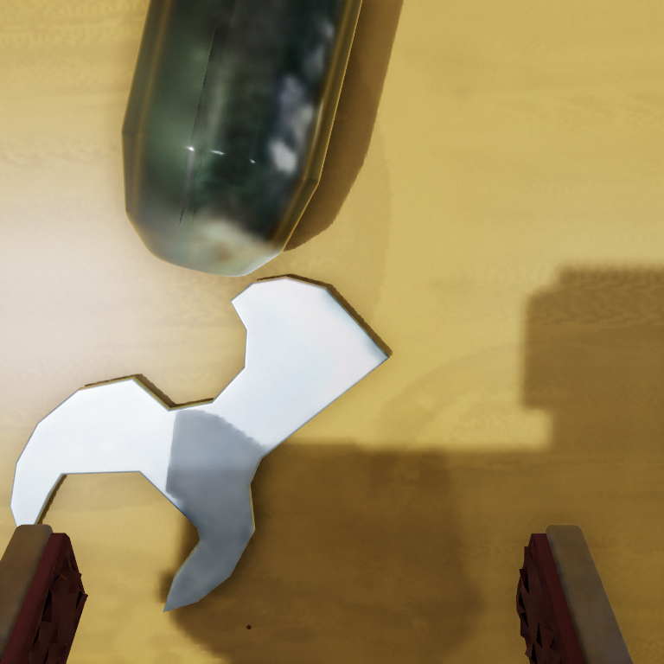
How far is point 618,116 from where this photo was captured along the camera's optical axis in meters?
0.138

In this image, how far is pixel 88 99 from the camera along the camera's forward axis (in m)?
0.138

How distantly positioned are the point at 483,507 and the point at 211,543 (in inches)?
2.24

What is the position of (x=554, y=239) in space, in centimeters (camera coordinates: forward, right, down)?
(14.2, 4.3, -1.8)

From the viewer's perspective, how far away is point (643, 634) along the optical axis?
0.520ft

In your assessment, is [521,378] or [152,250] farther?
[521,378]

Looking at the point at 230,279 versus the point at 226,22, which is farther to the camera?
the point at 230,279

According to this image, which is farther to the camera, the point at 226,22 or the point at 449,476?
the point at 449,476

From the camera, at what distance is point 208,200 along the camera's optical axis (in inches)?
4.35

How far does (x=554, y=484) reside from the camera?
5.99 inches

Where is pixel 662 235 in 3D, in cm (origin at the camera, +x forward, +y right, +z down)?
(14.2, 6.4, -1.9)

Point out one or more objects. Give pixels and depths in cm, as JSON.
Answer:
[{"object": "silver wrench", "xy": [119, 429], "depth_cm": 14.8}, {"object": "green handled screwdriver", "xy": [271, 96], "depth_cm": 10.8}]

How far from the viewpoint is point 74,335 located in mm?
147

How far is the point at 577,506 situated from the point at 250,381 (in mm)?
72

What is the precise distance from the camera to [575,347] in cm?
14.6

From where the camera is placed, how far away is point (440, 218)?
14.2 centimetres

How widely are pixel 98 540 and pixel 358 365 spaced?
67 millimetres

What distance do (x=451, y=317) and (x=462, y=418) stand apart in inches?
0.82
